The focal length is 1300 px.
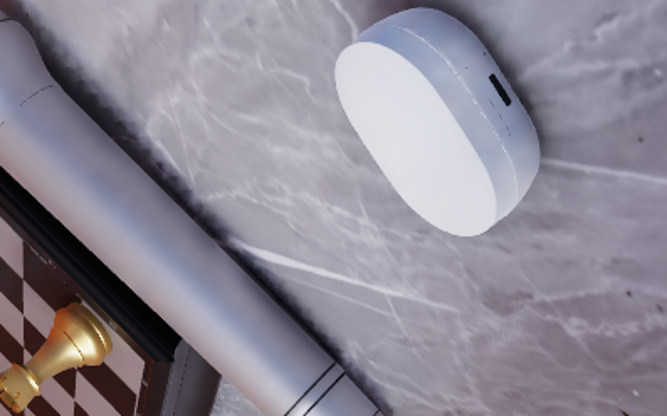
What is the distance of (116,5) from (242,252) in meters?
0.105

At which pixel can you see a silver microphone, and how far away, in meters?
(96, 190), 0.479 meters

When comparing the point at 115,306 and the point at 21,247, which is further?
the point at 21,247

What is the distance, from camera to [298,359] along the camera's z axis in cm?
47.4

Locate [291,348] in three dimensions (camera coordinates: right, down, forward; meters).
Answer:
(-0.015, 0.051, 0.475)

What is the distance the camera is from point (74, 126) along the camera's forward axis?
48.6 centimetres

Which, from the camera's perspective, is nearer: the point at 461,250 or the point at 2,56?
the point at 461,250

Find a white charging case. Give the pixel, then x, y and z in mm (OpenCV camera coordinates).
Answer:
(402, 72), at (17, -33, 313)

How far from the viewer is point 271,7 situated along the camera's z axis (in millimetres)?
382

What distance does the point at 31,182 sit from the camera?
487mm

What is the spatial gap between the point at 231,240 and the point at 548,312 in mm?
156

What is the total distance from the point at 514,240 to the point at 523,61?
0.065 metres

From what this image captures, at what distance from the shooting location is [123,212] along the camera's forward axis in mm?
478

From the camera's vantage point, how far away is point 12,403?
512mm

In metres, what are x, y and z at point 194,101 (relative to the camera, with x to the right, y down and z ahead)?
(-0.048, -0.037, 0.449)

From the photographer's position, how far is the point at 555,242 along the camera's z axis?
1.159ft

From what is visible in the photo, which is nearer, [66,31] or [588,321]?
[588,321]

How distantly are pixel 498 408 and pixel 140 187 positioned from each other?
6.18 inches

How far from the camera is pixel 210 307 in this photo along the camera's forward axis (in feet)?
1.556
